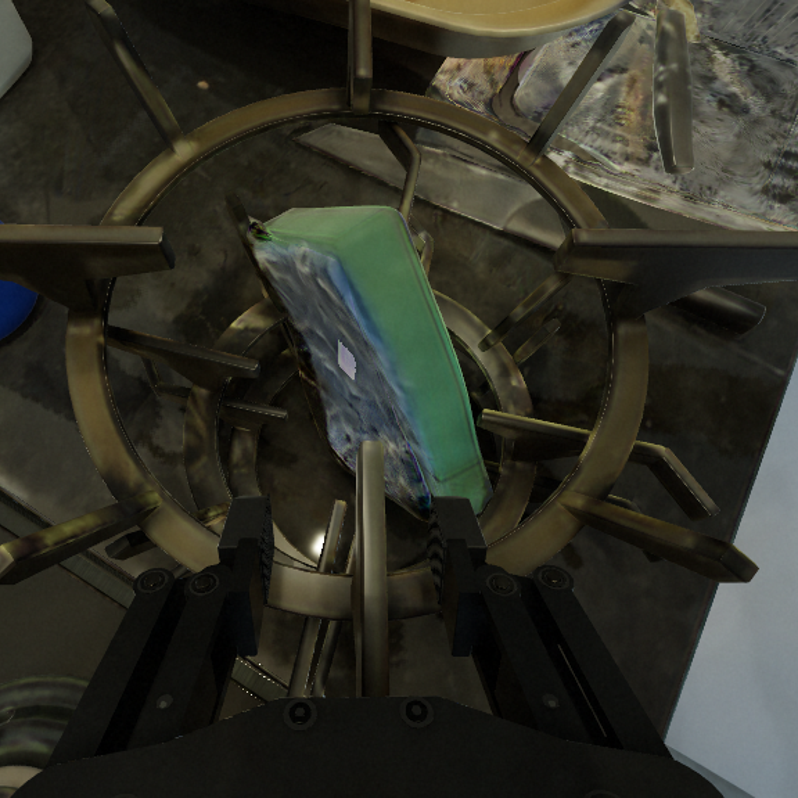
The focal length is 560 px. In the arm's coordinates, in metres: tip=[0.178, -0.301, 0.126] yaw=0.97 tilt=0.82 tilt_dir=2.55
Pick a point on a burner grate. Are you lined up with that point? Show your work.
Burner grate: pixel (522, 432)
Where the gripper would land if lowered straight down: (344, 547)
Offset right in the picture ≈ 0.057 m
Offset up in the picture ≈ 0.030 m
Picture right, in the arm's axes = (cos(yaw), sin(yaw)) = (cos(0.97), sin(0.97)) = (0.565, 0.825)
Picture up, in the arm's axes = (-sin(yaw), cos(yaw)) = (-0.825, 0.565)
Move = offset right × picture right + offset up × picture up = 0.057 × (0.565, 0.825) + 0.030 × (-0.825, 0.565) = (0.007, 0.064) m
Target = tip + move = (0.178, -0.301) + (0.007, 0.064) = (0.185, -0.237) m
Length of the move = √(0.007² + 0.064²) = 0.064 m
Lined up (within 0.02 m)? 0.064 ≥ 0.02, so no
